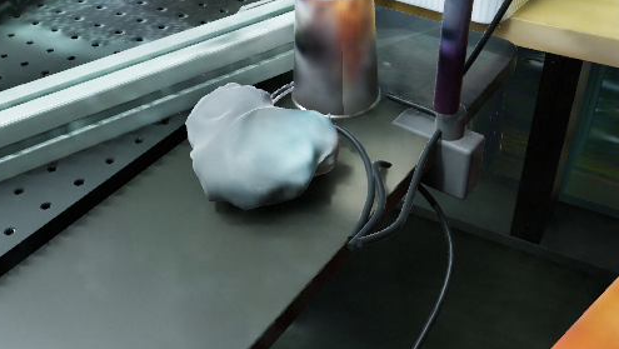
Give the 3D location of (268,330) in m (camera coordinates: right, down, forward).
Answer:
(-0.021, 0.079, 0.351)

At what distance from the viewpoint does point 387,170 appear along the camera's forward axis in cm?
44.4

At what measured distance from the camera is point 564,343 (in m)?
0.32

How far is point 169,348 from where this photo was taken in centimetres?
34.3

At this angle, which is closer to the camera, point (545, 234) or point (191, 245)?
point (191, 245)

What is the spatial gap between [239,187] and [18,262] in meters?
0.13

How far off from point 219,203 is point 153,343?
106mm

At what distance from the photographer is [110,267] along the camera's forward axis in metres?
0.39

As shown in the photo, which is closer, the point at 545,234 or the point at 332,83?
the point at 332,83

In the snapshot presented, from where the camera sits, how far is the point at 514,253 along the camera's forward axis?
4.719 feet

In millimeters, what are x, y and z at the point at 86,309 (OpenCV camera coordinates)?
(-116, 71, 364)

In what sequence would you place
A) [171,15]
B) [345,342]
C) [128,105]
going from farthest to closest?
1. [345,342]
2. [171,15]
3. [128,105]

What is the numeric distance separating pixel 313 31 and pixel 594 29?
29.6 centimetres

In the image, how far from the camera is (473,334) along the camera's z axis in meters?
1.28

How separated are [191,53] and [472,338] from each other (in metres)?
0.97

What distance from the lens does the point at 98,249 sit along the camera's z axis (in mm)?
398

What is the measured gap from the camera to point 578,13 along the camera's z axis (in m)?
0.64
